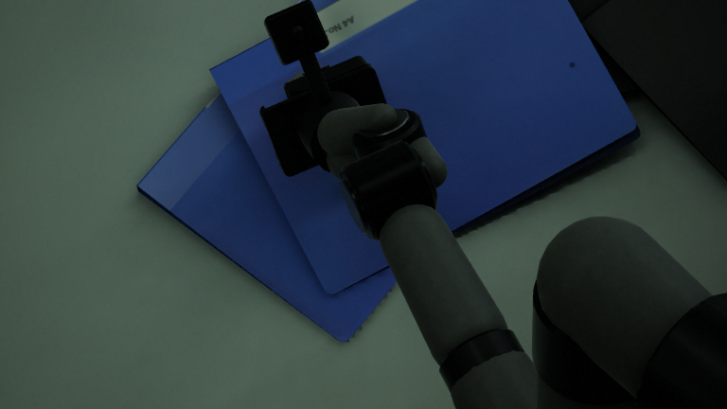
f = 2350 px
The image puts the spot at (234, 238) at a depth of 6.7 feet.
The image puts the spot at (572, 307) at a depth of 4.7 feet.
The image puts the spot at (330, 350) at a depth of 6.6 feet.
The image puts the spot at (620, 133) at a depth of 6.7 feet.
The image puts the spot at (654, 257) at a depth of 4.7 feet.
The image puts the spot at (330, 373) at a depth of 6.6 feet.
